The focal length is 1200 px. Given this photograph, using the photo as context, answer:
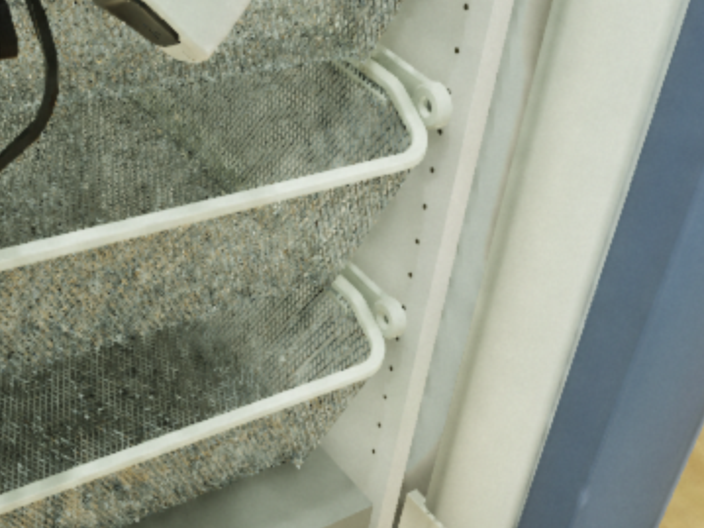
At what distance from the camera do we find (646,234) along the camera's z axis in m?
0.767

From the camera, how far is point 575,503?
88.6 centimetres

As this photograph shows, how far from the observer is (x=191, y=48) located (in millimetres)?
402

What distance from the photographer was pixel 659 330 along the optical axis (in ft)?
2.625

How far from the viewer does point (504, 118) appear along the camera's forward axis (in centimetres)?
85.3
